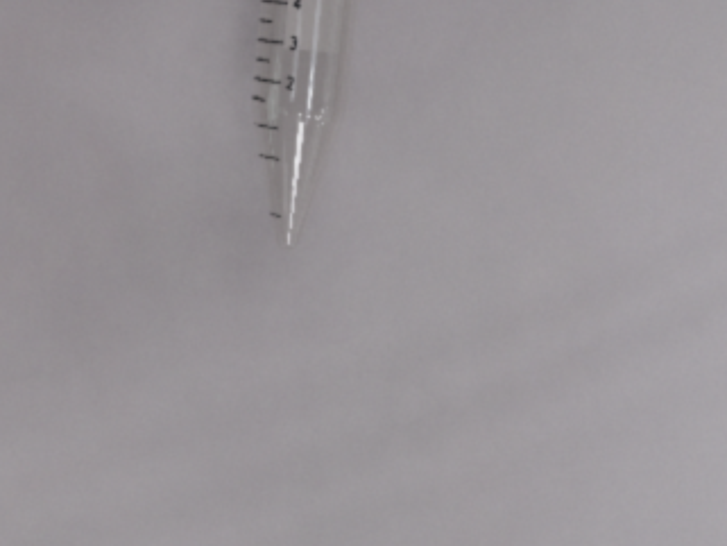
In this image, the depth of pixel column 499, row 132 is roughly 0.26 m.
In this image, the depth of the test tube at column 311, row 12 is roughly 0.24 m.
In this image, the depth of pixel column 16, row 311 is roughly 0.26 m.
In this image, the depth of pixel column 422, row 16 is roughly 0.26 m.
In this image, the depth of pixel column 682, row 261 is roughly 0.26 m.
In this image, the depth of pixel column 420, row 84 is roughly 0.26 m.
